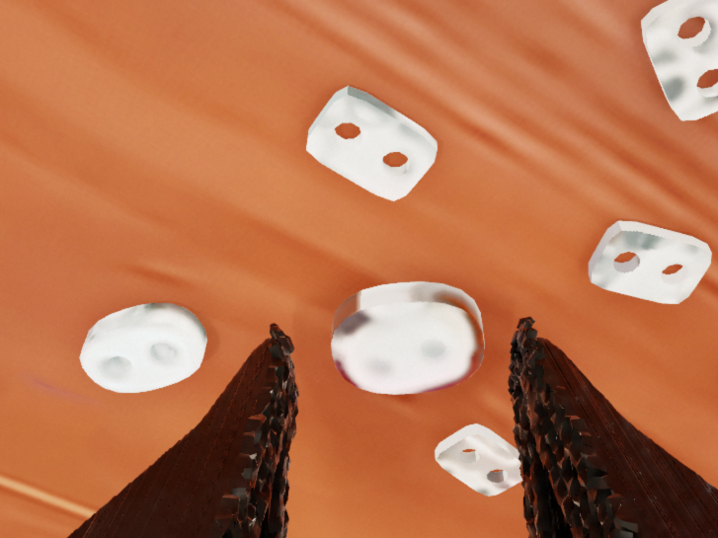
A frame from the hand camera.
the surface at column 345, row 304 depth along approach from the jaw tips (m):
0.006
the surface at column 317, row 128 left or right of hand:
left
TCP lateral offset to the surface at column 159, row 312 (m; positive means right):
-0.042
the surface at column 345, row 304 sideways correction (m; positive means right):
-0.010
